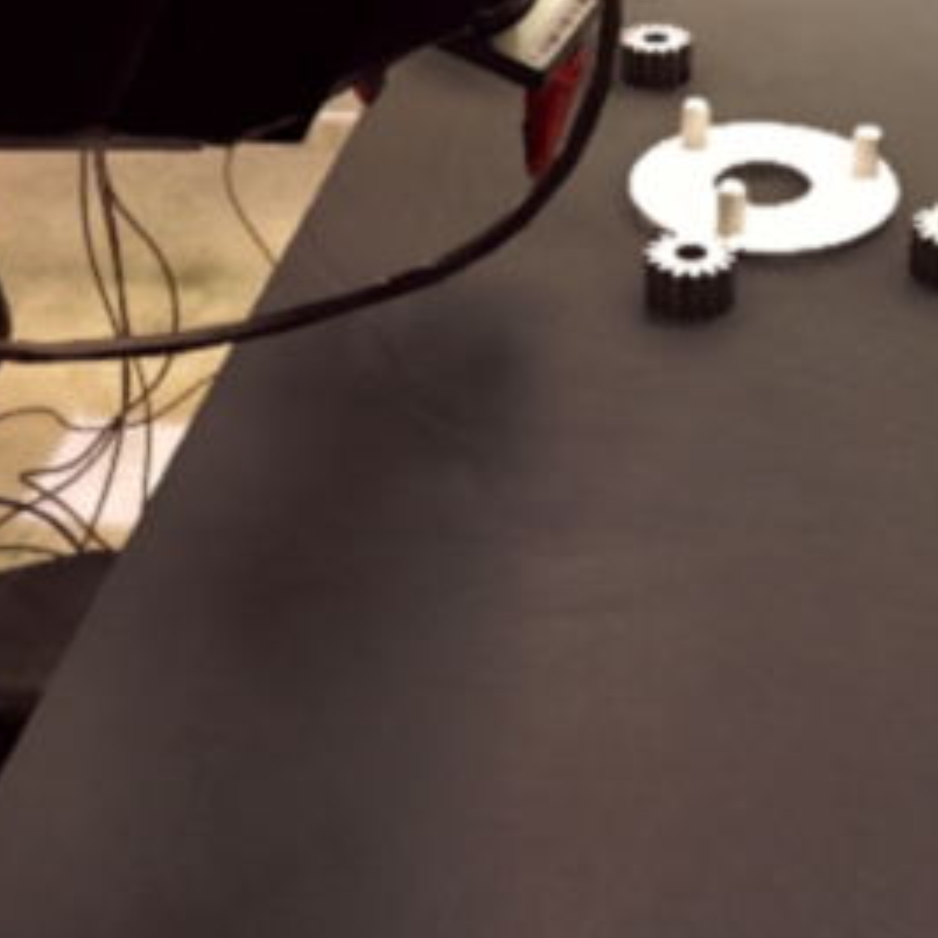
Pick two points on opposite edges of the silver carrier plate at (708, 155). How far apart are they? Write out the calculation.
Real size ~ 13.9 cm
Opposite edges: (633, 165), (895, 208)
Size in pixels = sqrt((895 - 633)**2 + (208 - 165)**2) = 266 px
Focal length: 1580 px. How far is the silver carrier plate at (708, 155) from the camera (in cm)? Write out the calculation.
Depth = focal length * real size / size in pixels = 1580 * 13.9 / 266 = 82.6 cm
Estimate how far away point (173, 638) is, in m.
0.56
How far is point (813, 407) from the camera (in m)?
0.67
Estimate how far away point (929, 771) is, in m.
0.50
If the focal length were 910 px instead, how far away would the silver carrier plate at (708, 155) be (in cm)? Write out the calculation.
Depth = focal length * real size / size in pixels = 910 * 13.9 / 266 = 47.6 cm
